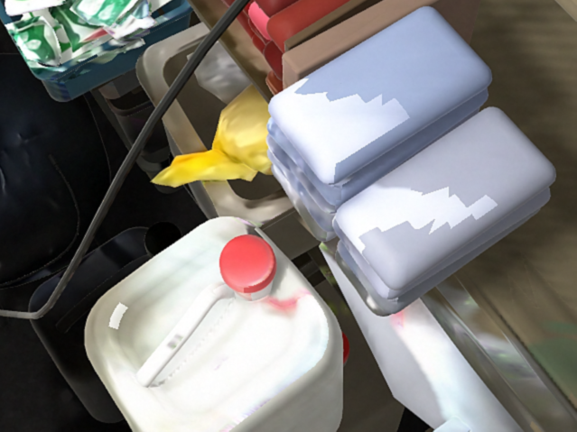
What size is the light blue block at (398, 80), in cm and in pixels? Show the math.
Real size ~ 21.5 cm
Edges: (294, 147), (463, 39)
Apparent size = sqrt((463 - 294)**2 + (147 - 39)**2) = 201 px
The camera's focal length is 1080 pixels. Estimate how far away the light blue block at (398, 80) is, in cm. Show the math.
Depth = focal length * real size / apparent size = 1080 * 21.5 / 201 = 115.5 cm
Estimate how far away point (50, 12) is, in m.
1.556
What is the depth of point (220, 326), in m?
1.302
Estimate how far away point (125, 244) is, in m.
1.835
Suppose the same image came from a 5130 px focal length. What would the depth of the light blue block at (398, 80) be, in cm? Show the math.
Depth = focal length * real size / apparent size = 5130 * 21.5 / 201 = 548.7 cm
